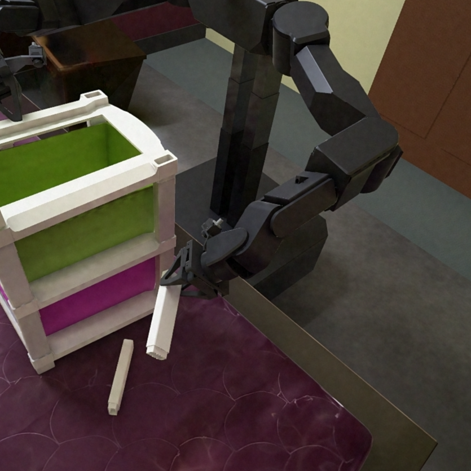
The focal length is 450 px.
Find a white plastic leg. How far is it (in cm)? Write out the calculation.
Location: (169, 313)
Edge pixels: (152, 318), (174, 323)
Size in the image = sqrt((174 - 152)**2 + (323 - 318)**2) = 23 px
Actual size ~ 4.0 cm
Depth = focal length * actual size / size in the image = 450 * 4.0 / 23 = 78.3 cm
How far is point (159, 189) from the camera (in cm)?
81.8
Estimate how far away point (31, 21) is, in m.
0.930
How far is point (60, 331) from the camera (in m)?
0.962
